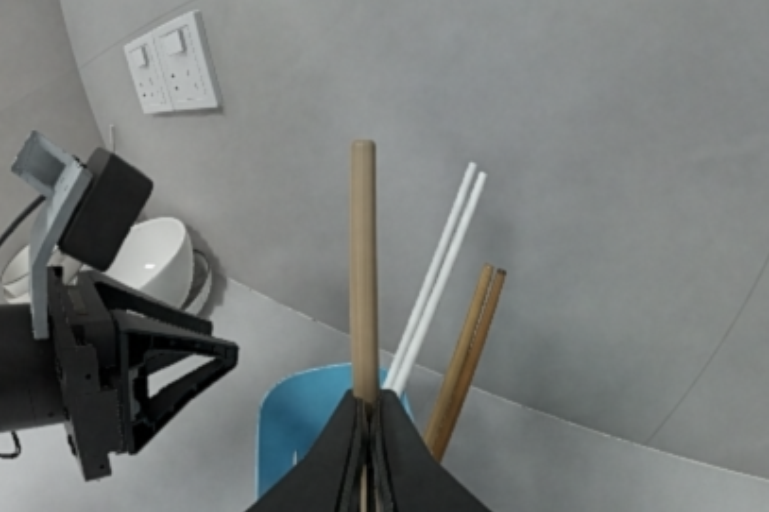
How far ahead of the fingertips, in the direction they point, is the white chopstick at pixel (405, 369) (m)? It's 0.080 m.
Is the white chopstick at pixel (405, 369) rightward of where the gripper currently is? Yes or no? yes
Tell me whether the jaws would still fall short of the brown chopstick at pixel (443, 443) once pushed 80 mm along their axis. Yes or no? no
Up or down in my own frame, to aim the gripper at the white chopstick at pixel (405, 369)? It's down.
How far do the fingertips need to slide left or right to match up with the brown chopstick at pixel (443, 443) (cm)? 2.8 cm to the right, roughly.
